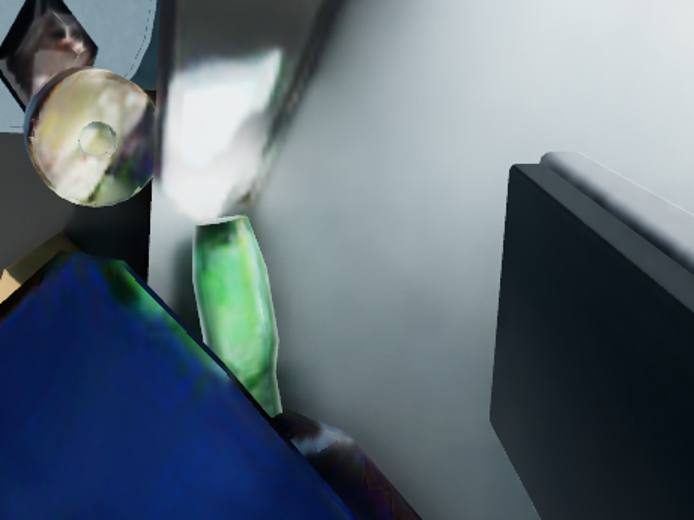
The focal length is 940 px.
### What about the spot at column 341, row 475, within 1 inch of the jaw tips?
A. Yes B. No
B

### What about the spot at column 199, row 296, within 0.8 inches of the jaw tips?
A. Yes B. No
B

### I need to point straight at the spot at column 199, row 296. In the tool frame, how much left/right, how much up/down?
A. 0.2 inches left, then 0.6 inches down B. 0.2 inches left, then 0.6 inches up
A

